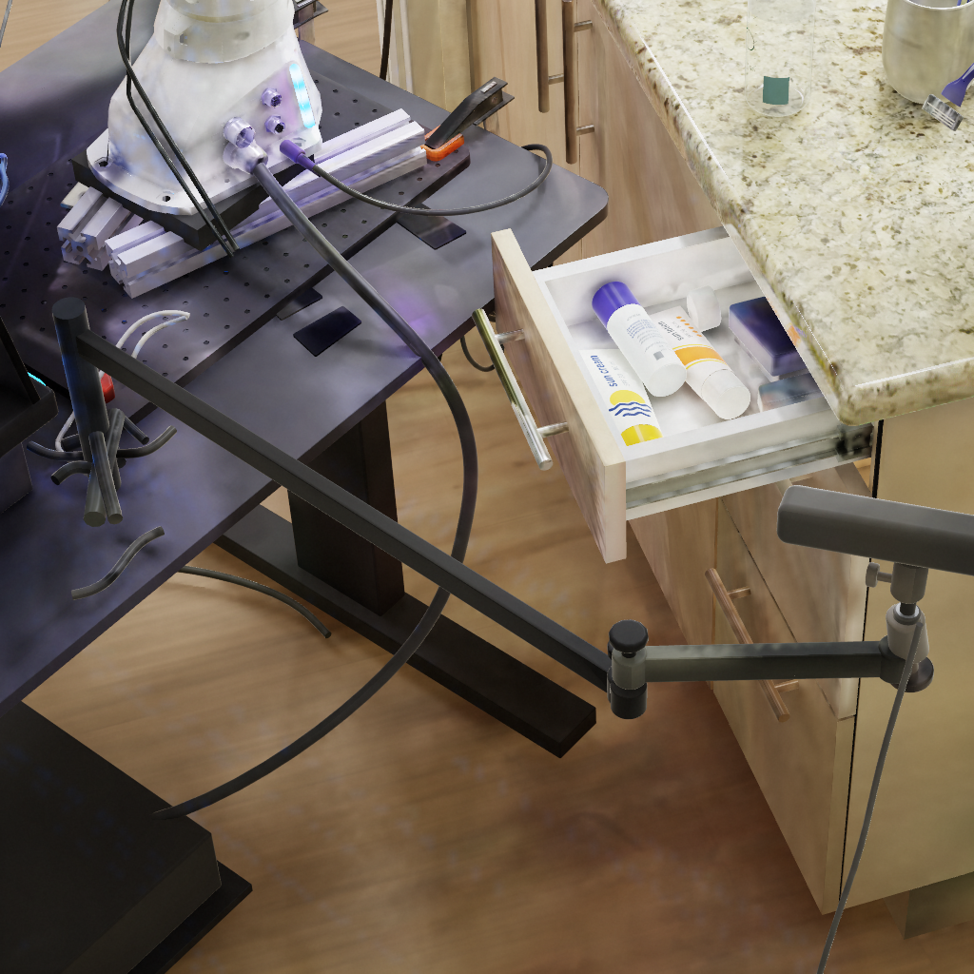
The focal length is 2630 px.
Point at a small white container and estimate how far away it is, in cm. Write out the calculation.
Pixel: (707, 315)
Endpoints: (697, 288), (710, 329)
Size in pixels = sqrt((710 - 697)**2 + (329 - 288)**2) = 43 px
Actual size ~ 3.7 cm
Distance from the camera = focal length * actual size / size in pixels = 2630 * 3.7 / 43 = 226.3 cm
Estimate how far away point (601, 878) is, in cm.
274.5
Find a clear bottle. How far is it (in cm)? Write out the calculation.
Pixel: (790, 77)
Endpoints: (745, 56), (812, 59)
Size in pixels = sqrt((812 - 745)**2 + (59 - 56)**2) = 67 px
Actual size ~ 5.7 cm
Distance from the camera = focal length * actual size / size in pixels = 2630 * 5.7 / 67 = 223.7 cm
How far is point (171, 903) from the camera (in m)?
2.623
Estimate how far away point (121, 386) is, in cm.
223.9
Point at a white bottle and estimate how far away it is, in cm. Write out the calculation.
Pixel: (664, 362)
Endpoints: (629, 362), (663, 338)
Size in pixels = sqrt((663 - 629)**2 + (362 - 338)**2) = 42 px
Actual size ~ 3.5 cm
Distance from the camera = focal length * actual size / size in pixels = 2630 * 3.5 / 42 = 219.2 cm
